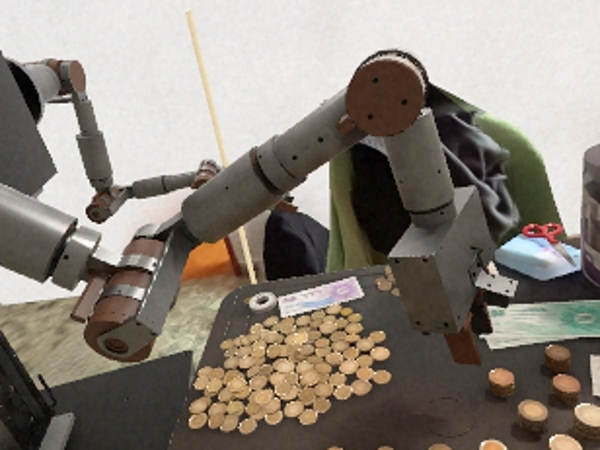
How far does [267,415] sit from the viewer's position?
1.965 feet

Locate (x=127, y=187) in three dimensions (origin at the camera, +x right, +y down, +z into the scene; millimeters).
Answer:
(-528, -111, 1336)

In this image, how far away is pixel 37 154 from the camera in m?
0.888

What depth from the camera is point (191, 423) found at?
0.611 m

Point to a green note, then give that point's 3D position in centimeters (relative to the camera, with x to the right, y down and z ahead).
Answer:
[587,314], at (38.3, 12.1, 64.6)

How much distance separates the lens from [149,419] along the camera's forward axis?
1100 millimetres

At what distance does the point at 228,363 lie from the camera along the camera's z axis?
70.5 cm

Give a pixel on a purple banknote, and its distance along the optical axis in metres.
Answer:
[324, 297], 0.813 metres

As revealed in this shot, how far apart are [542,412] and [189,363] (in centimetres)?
96.4

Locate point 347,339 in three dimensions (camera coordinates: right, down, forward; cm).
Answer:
(6.8, 17.4, 69.3)

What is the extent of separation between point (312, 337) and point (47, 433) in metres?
0.844

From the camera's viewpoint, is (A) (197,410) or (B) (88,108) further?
(B) (88,108)

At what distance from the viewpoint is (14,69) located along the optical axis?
917mm

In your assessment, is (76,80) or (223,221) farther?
(76,80)

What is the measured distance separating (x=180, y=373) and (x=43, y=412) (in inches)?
13.75

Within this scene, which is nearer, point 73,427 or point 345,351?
point 345,351

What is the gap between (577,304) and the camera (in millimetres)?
667

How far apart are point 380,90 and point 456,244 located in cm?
17.7

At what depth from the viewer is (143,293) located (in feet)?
1.385
